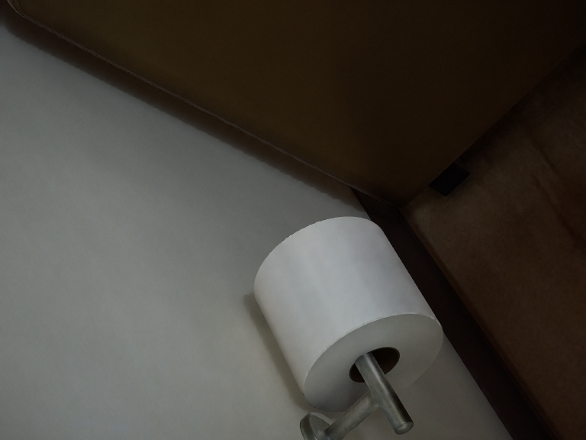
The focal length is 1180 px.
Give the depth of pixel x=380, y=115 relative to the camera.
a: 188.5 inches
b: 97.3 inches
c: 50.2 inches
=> c: 50.2 inches
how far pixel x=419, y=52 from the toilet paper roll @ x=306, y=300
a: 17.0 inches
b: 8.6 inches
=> a: 17.0 inches
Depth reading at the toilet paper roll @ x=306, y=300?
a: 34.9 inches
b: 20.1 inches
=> a: 34.9 inches
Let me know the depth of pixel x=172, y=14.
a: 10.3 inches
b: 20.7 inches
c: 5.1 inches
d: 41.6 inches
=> d: 41.6 inches
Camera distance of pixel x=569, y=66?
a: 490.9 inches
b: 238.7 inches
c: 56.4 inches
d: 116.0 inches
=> c: 56.4 inches
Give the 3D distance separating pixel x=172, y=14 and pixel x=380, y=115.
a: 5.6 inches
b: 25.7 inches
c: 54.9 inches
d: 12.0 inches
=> d: 12.0 inches
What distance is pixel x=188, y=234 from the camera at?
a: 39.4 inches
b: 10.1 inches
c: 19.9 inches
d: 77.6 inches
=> a: 39.4 inches
